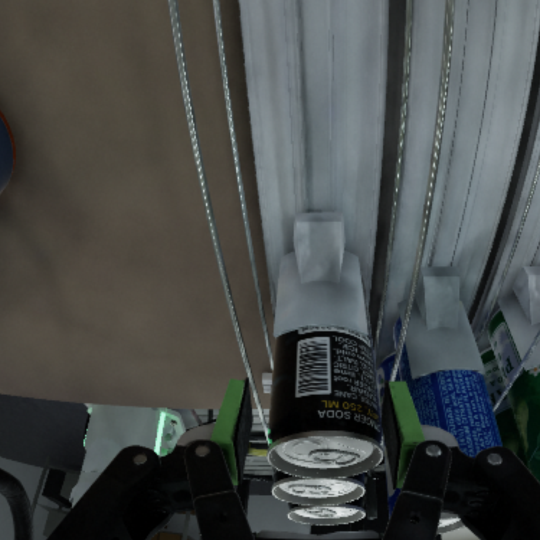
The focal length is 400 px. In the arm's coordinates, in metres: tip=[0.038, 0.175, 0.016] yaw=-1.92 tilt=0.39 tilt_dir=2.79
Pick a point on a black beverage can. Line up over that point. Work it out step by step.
Black beverage can: pixel (327, 511)
Where the gripper would land: (316, 325)
Offset right in the image: about 0.009 m
Offset up in the image: about -0.124 m
Image right, in the arm's axes = (cos(yaw), sin(yaw)) = (cos(-1.92), sin(-1.92)) = (-0.342, -0.940)
Image up, in the arm's axes = (-sin(yaw), cos(yaw)) = (0.940, -0.342)
Move = offset right * image right + offset up * image up = 0.009 * (-0.342, -0.940) + (-0.124) * (0.940, -0.342) = (-0.120, 0.034) m
New position = tip + move = (0.038, 0.175) + (-0.120, 0.034) = (-0.082, 0.209) m
Distance to move = sqrt((-0.120)^2 + 0.034^2) = 0.125 m
Lined up to begin with (within 0.02 m)? 0.125 >= 0.02, so no
